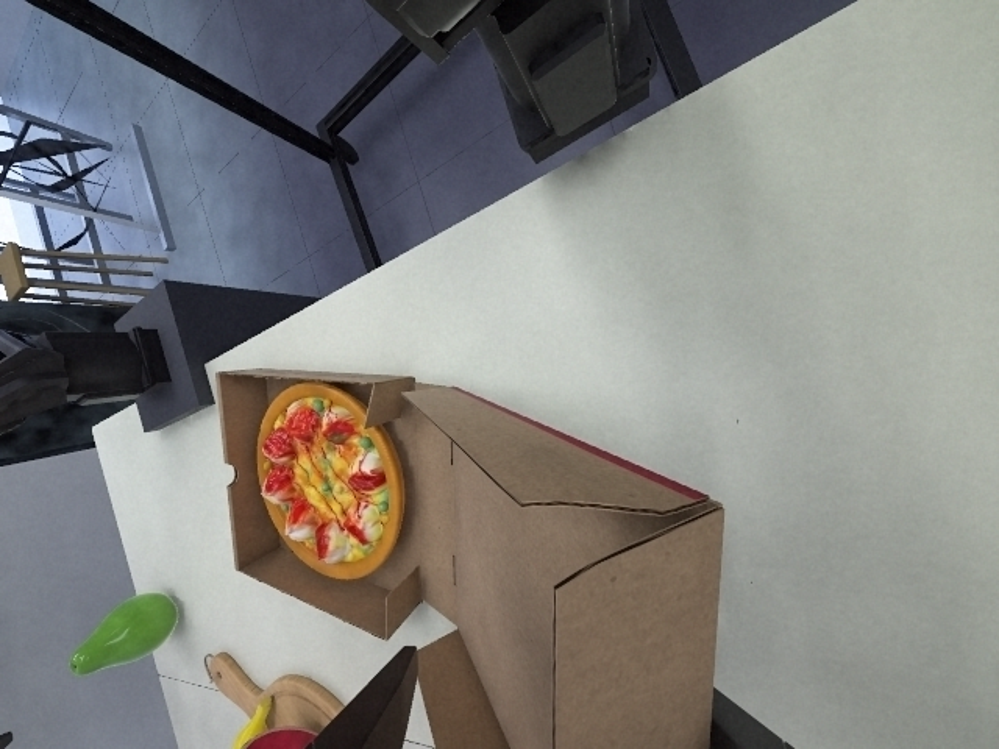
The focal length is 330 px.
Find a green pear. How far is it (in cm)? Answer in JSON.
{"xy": [138, 618], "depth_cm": 41.1}
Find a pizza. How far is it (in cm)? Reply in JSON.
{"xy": [331, 523], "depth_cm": 27.4}
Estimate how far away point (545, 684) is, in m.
0.134
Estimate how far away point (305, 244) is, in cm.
138.5
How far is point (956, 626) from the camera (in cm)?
14.3
